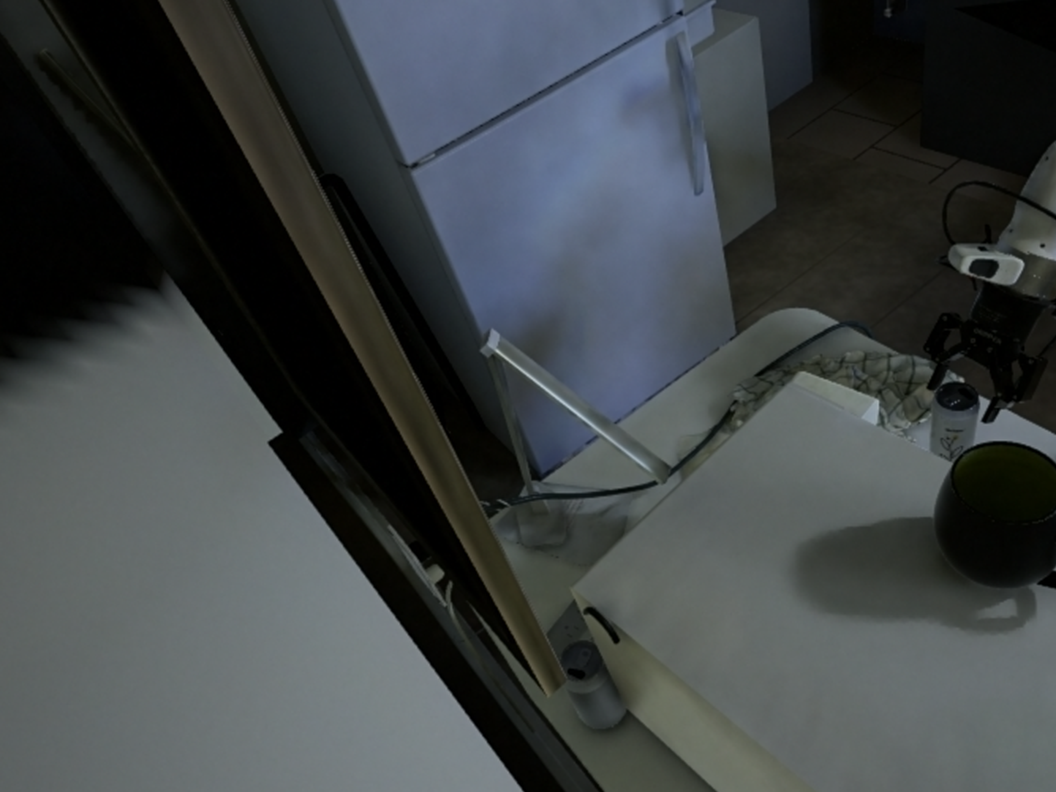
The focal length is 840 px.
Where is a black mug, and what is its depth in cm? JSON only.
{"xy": [980, 505], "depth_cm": 78.2}
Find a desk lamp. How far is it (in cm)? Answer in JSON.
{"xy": [525, 365], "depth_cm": 106.7}
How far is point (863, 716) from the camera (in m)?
0.693
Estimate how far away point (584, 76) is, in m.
1.761
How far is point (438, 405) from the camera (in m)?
2.432
